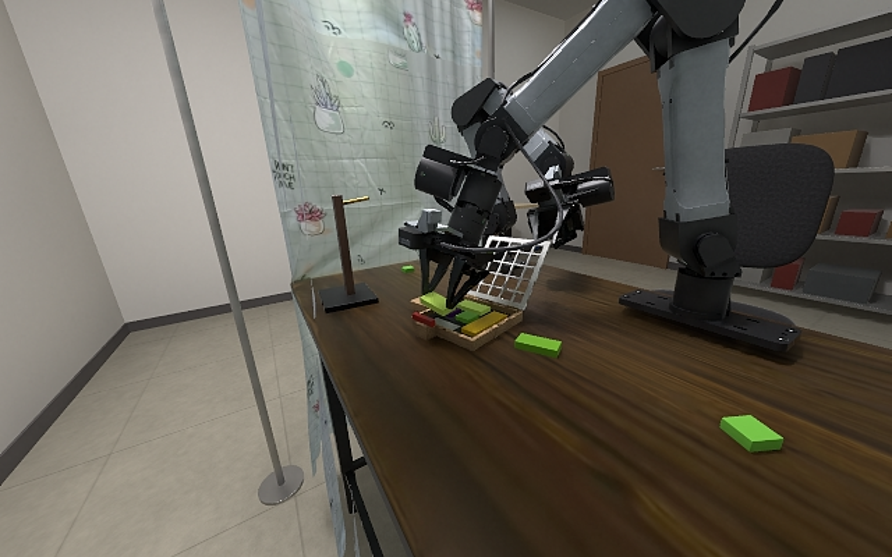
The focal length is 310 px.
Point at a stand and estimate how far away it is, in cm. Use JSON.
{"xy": [353, 295], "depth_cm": 61.8}
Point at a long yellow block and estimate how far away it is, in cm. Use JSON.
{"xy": [487, 319], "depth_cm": 47.9}
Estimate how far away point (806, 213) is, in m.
1.025
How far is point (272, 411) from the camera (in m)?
1.407
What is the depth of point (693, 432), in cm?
27.3
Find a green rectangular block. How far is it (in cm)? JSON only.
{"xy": [551, 344], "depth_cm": 40.6}
